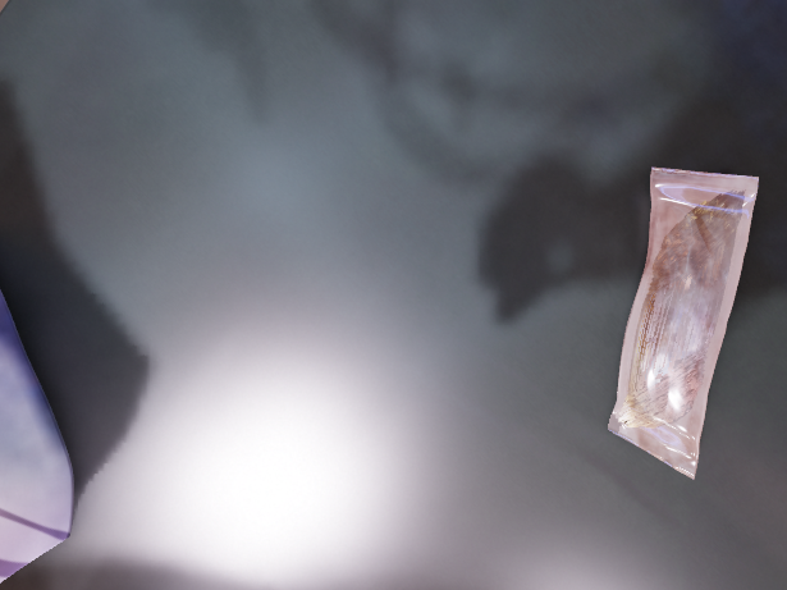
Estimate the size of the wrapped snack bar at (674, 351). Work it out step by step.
Actual size ≈ 12.5 cm
Opposite edges: (657, 457), (705, 173)
Apparent size = √((705 − 657)² + (457 − 173)²) = 288 px
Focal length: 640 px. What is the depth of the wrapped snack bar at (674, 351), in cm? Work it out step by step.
Distance from the camera = focal length × actual size / apparent size = 640 × 12.5 / 288 = 27.8 cm
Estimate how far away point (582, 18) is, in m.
0.270
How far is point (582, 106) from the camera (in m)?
0.276
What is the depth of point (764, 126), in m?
0.275
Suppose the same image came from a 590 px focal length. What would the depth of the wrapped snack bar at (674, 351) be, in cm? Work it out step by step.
Distance from the camera = focal length × actual size / apparent size = 590 × 12.5 / 288 = 25.6 cm
